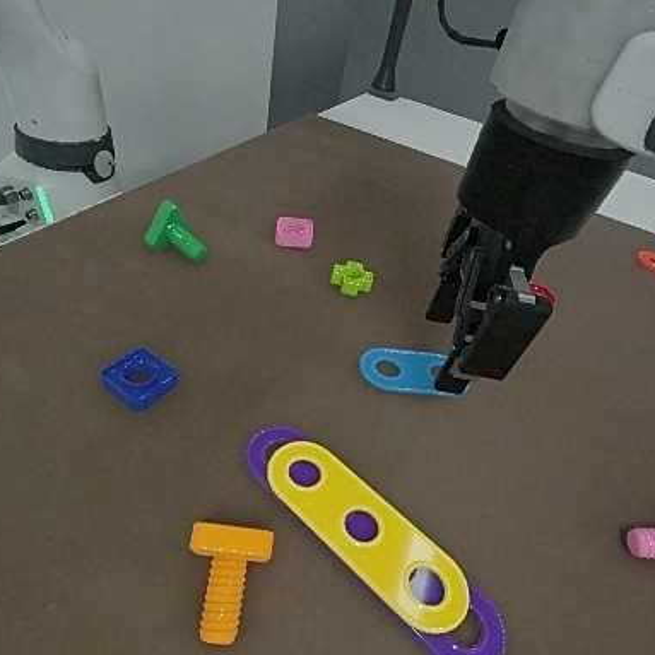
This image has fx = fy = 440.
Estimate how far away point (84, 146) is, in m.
0.581
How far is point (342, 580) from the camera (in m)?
0.274
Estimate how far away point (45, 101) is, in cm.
53.4
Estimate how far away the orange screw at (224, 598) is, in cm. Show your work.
Real size: about 5.7 cm
Opposite edges: (219, 642), (233, 526)
Apparent size = sqrt((233 - 219)^2 + (642 - 526)^2) = 117 px
Depth = focal length * real size / apparent size = 440 * 5.7 / 117 = 21.4 cm
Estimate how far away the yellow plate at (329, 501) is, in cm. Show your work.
Real size: about 15.5 cm
Opposite edges: (282, 447), (461, 622)
Apparent size = sqrt((461 - 282)^2 + (622 - 447)^2) = 250 px
Depth = focal length * real size / apparent size = 440 * 15.5 / 250 = 27.3 cm
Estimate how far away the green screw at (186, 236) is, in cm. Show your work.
Real size: about 5.7 cm
Opposite edges: (153, 220), (205, 246)
Apparent size = sqrt((205 - 153)^2 + (246 - 220)^2) = 58 px
Depth = focal length * real size / apparent size = 440 * 5.7 / 58 = 43.2 cm
